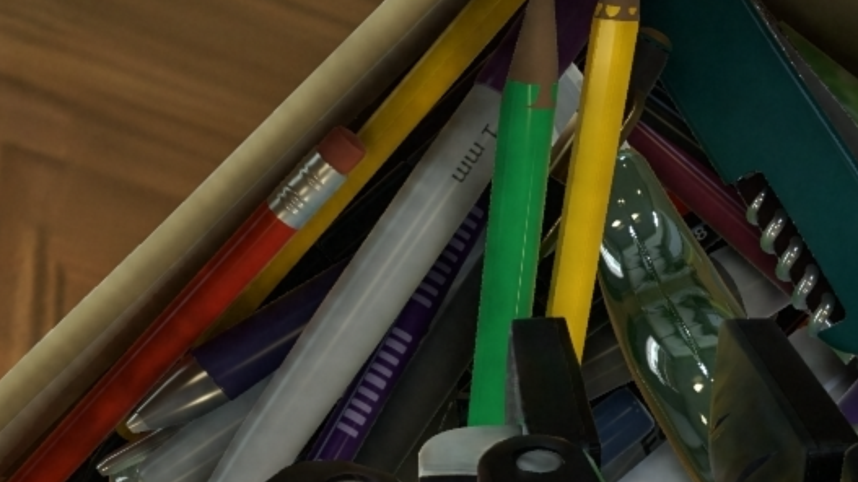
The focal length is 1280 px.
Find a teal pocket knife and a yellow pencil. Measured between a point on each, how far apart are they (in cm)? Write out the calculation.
Teal pocket knife: at (752, 101), depth ~ 22.0 cm
Yellow pencil: at (596, 144), depth ~ 20.1 cm
Difference in the image plane ~ 3.0 cm
Depth difference = 22.0 - 20.1 = 1.9 cm
Total distance = sqrt(difference in the image plane**2 + depth difference**2) = sqrt(3.0**2 + 1.9**2) = 3.6 cm
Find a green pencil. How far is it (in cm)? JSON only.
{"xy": [521, 158], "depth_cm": 19.6}
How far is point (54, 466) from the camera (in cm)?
23.2
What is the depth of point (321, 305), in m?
0.219
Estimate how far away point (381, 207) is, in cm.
23.4
